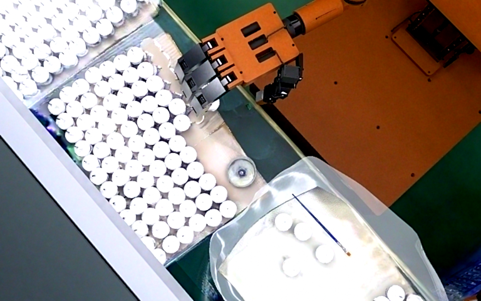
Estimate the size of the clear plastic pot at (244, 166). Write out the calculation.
Physical span: about 6.5 cm
Edges: (241, 156), (241, 186)
Span in the image = 186 - 156 = 30 px
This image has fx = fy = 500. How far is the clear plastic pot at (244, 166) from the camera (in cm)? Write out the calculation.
Distance = focal length * physical span / span in the image = 500 * 6.5 / 30 = 108.3 cm
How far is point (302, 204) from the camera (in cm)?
107.2
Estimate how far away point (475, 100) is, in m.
1.539
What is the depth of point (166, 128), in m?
1.057
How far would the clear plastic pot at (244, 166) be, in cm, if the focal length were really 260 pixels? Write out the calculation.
Distance = focal length * physical span / span in the image = 260 * 6.5 / 30 = 56.3 cm
